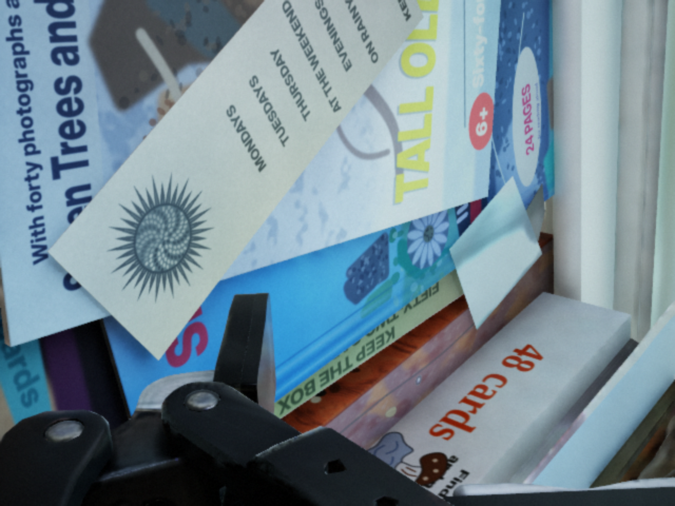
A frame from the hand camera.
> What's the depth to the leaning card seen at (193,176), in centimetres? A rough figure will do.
23 cm
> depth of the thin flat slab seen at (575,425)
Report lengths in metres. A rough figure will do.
0.33 m
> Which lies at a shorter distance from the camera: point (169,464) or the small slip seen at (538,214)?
point (169,464)
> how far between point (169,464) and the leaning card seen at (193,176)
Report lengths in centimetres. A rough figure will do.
13 cm
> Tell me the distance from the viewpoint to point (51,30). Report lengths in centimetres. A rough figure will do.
19 cm
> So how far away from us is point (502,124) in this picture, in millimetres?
355 mm
